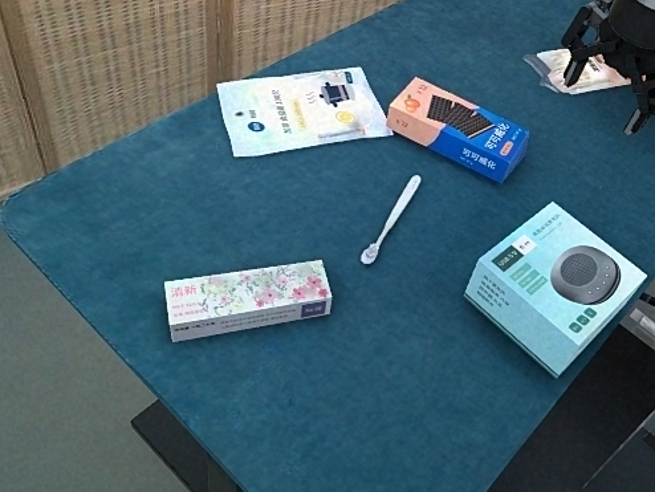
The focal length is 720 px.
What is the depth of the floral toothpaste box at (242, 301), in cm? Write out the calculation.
Physical size ≈ 19.7 cm
Edges: (168, 312), (330, 289)
Apparent size = sqrt((330 - 168)^2 + (312 - 289)^2) = 164 px
Depth = focal length * physical size / apparent size = 720 * 19.7 / 164 = 86.5 cm
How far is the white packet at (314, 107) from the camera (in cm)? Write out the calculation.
Physical size ≈ 25.7 cm
Edges: (224, 121), (376, 98)
Apparent size = sqrt((376 - 224)^2 + (121 - 98)^2) = 154 px
Depth = focal length * physical size / apparent size = 720 * 25.7 / 154 = 120.2 cm
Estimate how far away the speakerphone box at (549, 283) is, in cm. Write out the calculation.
Physical size ≈ 18.6 cm
Edges: (505, 334), (593, 234)
Apparent size = sqrt((593 - 505)^2 + (334 - 234)^2) = 133 px
Depth = focal length * physical size / apparent size = 720 * 18.6 / 133 = 100.7 cm
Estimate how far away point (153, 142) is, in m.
1.090
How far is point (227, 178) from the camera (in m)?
1.072
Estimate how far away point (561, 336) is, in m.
0.903
